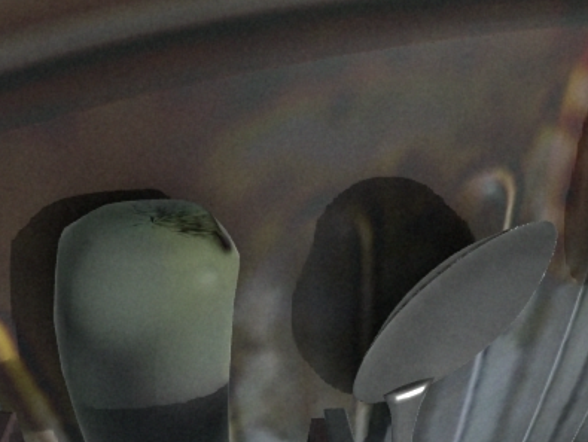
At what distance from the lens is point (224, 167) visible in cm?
8.9

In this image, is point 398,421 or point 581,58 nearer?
point 581,58

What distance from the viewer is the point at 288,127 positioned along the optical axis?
89 mm

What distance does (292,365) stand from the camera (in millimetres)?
119

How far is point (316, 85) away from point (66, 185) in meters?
0.041

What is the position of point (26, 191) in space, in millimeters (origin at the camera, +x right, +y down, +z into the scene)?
(-40, -5, 78)

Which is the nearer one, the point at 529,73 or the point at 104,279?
the point at 104,279

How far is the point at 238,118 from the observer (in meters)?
0.085

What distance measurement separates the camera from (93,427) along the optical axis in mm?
86

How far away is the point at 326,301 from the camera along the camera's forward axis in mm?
110

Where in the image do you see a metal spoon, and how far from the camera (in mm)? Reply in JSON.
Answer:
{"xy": [408, 363], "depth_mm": 130}

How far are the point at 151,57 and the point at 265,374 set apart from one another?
7.2 cm

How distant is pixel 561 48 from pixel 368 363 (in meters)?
0.075

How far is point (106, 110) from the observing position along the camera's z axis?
0.252 ft

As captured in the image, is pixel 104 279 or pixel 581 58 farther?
pixel 581 58

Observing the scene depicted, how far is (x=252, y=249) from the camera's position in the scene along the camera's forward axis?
0.099 metres

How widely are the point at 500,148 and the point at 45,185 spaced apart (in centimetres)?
8.4

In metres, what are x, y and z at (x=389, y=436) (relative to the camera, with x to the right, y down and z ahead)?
(0.028, 0.060, 0.151)
